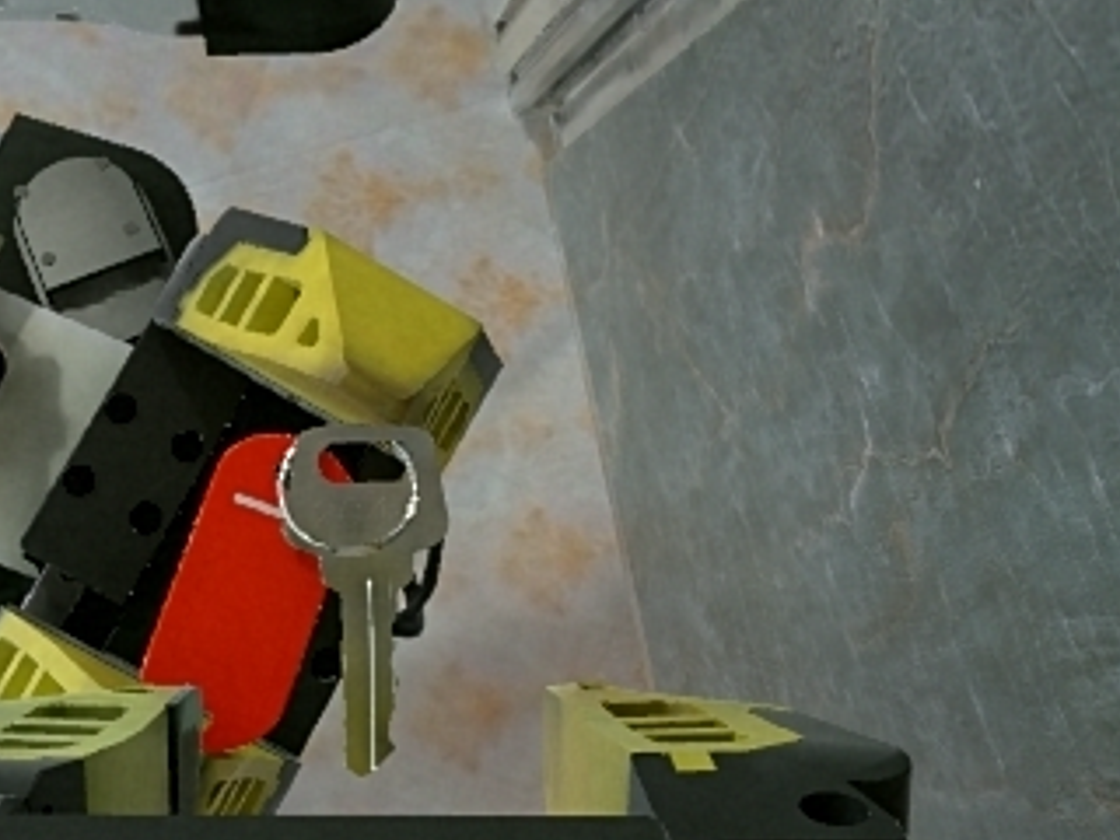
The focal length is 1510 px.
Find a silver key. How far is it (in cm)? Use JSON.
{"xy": [320, 502], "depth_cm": 22.5}
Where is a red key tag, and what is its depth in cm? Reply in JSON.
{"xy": [250, 617], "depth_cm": 22.3}
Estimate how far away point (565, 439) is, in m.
0.833
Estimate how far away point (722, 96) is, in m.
0.503
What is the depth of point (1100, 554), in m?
0.327
